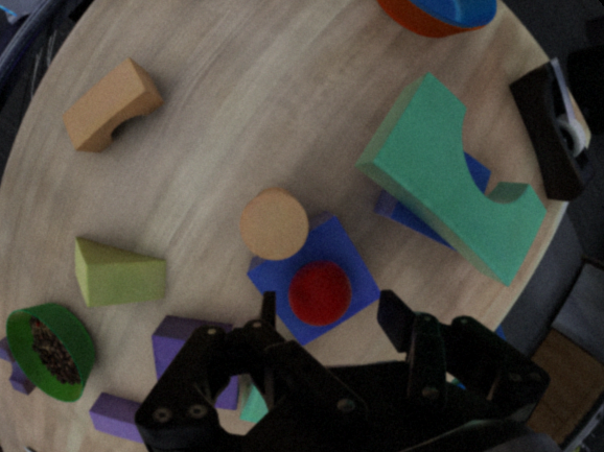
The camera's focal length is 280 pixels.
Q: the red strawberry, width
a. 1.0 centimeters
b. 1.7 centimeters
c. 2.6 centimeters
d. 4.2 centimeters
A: d.
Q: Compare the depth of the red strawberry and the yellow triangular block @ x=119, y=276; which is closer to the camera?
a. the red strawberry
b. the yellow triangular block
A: a.
